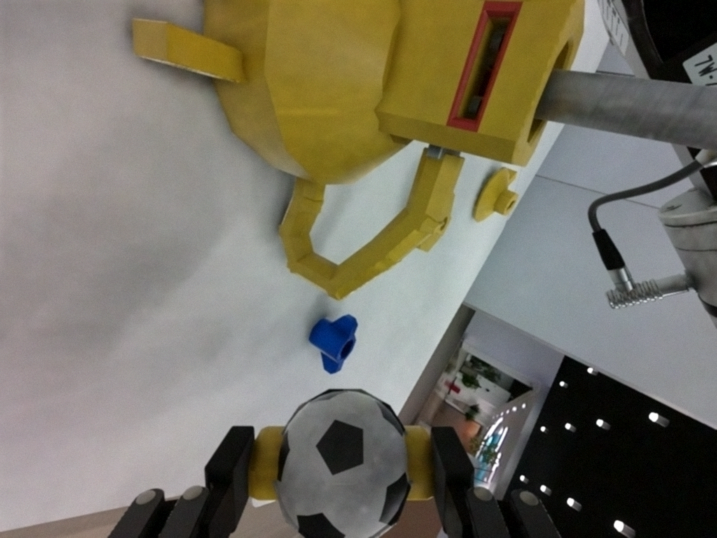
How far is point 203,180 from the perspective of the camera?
96 millimetres

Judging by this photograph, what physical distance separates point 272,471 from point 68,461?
2.60 inches

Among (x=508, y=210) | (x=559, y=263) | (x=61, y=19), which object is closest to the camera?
(x=61, y=19)

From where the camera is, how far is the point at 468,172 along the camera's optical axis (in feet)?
1.056

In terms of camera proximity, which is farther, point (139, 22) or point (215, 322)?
point (215, 322)

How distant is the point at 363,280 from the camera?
0.109 metres

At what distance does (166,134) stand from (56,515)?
12.8cm

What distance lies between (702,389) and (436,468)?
0.778 meters

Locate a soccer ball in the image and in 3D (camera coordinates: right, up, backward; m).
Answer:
(329, 451), at (-0.008, -0.051, -0.087)

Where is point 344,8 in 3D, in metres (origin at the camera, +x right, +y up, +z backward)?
(-0.003, 0.057, -0.068)

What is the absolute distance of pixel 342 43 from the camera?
71mm

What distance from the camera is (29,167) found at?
0.065m

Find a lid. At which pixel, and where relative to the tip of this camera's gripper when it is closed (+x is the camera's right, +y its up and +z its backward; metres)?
[503,204], offset (0.184, 0.139, -0.288)

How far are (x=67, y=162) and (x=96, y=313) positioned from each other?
4.1 cm

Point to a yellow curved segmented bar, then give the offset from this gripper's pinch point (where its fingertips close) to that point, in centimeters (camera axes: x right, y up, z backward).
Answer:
[430,192], offset (2.5, 8.0, 1.2)

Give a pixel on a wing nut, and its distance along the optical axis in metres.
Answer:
(341,337), 0.183 metres

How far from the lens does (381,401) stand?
108mm

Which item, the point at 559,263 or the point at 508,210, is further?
the point at 559,263

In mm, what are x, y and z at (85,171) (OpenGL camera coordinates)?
(-63, 23, -72)

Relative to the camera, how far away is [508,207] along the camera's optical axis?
1.314 ft

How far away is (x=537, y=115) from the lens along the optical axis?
0.239 feet
